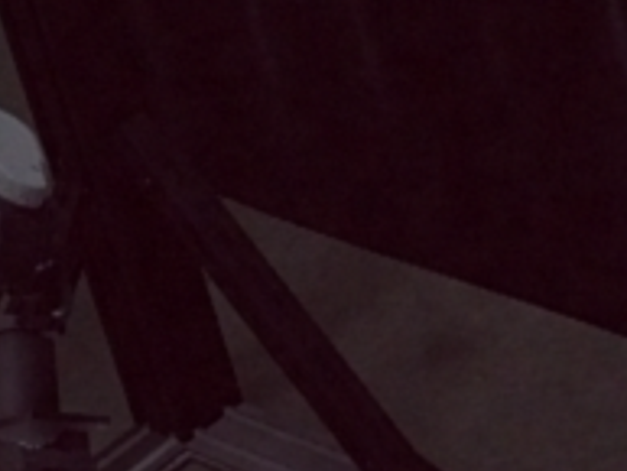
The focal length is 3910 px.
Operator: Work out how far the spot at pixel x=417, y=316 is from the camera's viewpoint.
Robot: 3.93 meters
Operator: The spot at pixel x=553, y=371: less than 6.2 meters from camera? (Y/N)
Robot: Y
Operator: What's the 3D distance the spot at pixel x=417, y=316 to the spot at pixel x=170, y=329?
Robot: 0.30 meters
